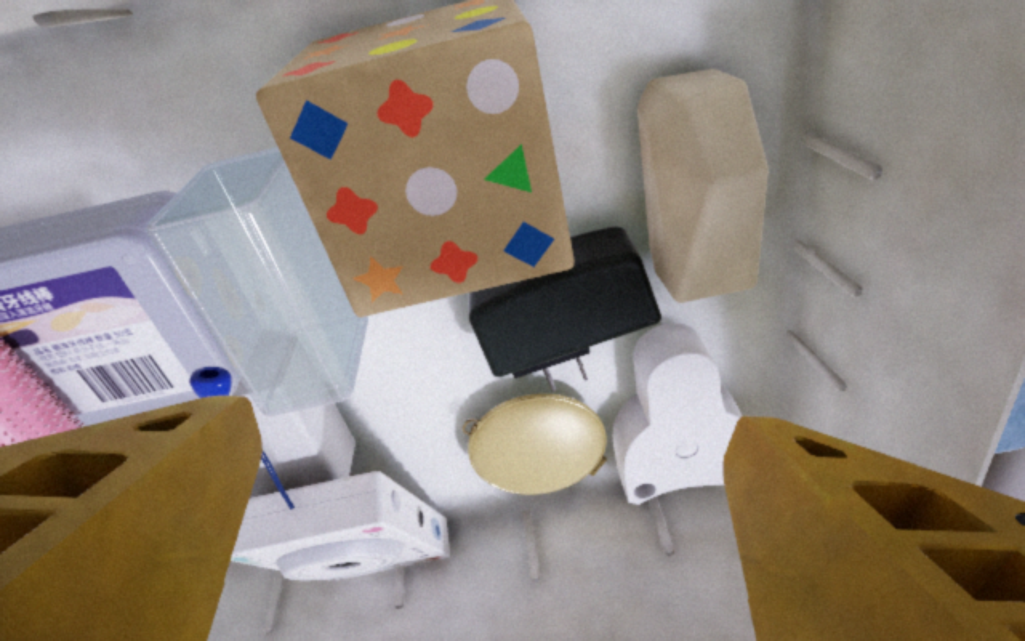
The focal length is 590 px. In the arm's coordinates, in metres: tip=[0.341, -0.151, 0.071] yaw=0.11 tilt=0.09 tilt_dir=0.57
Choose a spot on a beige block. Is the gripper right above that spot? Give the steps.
Beige block: at (700, 149)
Spot straight below the gripper: (480, 272)
Offset right in the image ≈ 0.055 m
Offset up in the image ≈ 0.025 m
Image right, in the arm's axes = (cos(yaw), sin(yaw)) = (cos(0.11), sin(0.11)) = (0.994, 0.110)
Image up, in the arm's axes = (-sin(yaw), cos(yaw)) = (-0.110, 0.994)
Move = offset right × image right + offset up × image up = 0.055 × (0.994, 0.110) + 0.025 × (-0.110, 0.994) = (0.052, 0.031) m
Target = tip + move = (0.341, -0.151) + (0.052, 0.031) = (0.393, -0.120) m
Distance to move = √(0.052² + 0.031²) = 0.061 m
Lined up (within 0.02 m)? 0.061 ≥ 0.02, so no
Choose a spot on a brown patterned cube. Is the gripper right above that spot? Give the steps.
Brown patterned cube: at (447, 156)
Spot straight below the gripper: (480, 272)
Offset right in the image ≈ -0.007 m
Offset up in the image ≈ 0.028 m
Image right, in the arm's axes = (cos(yaw), sin(yaw)) = (cos(0.11), sin(0.11)) = (0.994, 0.110)
Image up, in the arm's axes = (-sin(yaw), cos(yaw)) = (-0.110, 0.994)
Move = offset right × image right + offset up × image up = -0.007 × (0.994, 0.110) + 0.028 × (-0.110, 0.994) = (-0.010, 0.027) m
Target = tip + move = (0.341, -0.151) + (-0.010, 0.027) = (0.331, -0.124) m
Distance to move = √((-0.010)² + 0.027²) = 0.029 m
Lined up (within 0.02 m)? 0.029 ≥ 0.02, so no
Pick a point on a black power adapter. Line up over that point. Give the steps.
Black power adapter: at (566, 313)
Spot straight below the gripper: (480, 272)
Offset right in the image ≈ 0.029 m
Offset up in the image ≈ -0.034 m
Image right, in the arm's axes = (cos(yaw), sin(yaw)) = (cos(0.11), sin(0.11)) = (0.994, 0.110)
Image up, in the arm's axes = (-sin(yaw), cos(yaw)) = (-0.110, 0.994)
Move = offset right × image right + offset up × image up = 0.029 × (0.994, 0.110) + (-0.034) × (-0.110, 0.994) = (0.033, -0.031) m
Target = tip + move = (0.341, -0.151) + (0.033, -0.031) = (0.374, -0.182) m
Distance to move = √(0.033² + (-0.031)²) = 0.045 m
Lined up to begin with (within 0.02 m)? 0.045 ≥ 0.02, so no
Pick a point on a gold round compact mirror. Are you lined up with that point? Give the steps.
Gold round compact mirror: at (518, 446)
Spot straight below the gripper: (480, 272)
Offset right in the image ≈ 0.018 m
Offset up in the image ≈ -0.101 m
Image right, in the arm's axes = (cos(yaw), sin(yaw)) = (cos(0.11), sin(0.11)) = (0.994, 0.110)
Image up, in the arm's axes = (-sin(yaw), cos(yaw)) = (-0.110, 0.994)
Move = offset right × image right + offset up × image up = 0.018 × (0.994, 0.110) + (-0.101) × (-0.110, 0.994) = (0.029, -0.098) m
Target = tip + move = (0.341, -0.151) + (0.029, -0.098) = (0.370, -0.249) m
Distance to move = √(0.029² + (-0.098)²) = 0.102 m
Lined up (within 0.02 m)? 0.102 ≥ 0.02, so no
